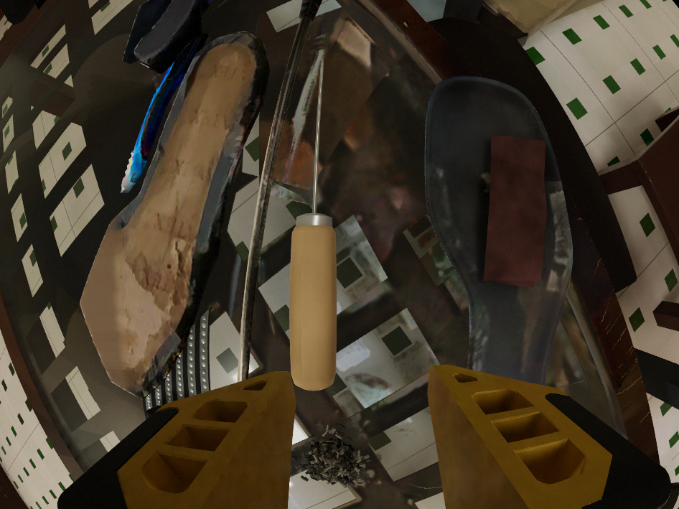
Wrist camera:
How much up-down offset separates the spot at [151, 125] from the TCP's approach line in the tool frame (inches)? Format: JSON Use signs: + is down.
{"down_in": -3}

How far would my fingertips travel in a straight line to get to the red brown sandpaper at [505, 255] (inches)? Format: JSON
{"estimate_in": 4}

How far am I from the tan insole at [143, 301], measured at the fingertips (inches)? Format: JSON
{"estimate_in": 6}

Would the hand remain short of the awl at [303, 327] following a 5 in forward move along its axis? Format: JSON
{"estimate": false}

